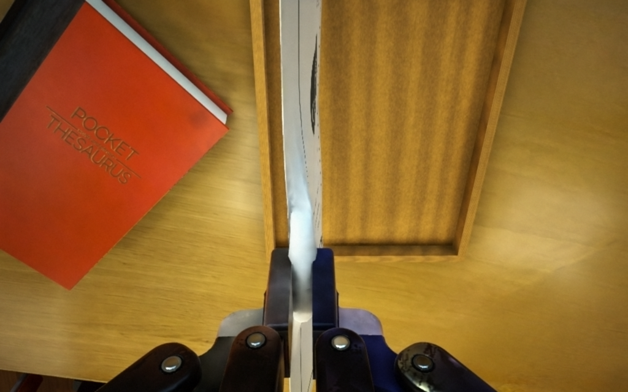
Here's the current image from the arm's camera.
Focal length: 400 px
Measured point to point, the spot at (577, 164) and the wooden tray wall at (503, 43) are 156 millimeters apart.
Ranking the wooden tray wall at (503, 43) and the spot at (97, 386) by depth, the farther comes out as the spot at (97, 386).
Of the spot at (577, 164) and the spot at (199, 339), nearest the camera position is the spot at (577, 164).
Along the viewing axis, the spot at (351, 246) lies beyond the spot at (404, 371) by 325 millimeters.
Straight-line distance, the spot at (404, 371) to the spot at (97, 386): 755 millimeters.
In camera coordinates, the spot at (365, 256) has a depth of 400 millimeters.
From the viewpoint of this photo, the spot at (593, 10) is 315 millimeters away.
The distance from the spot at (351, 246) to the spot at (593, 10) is 288 millimeters.
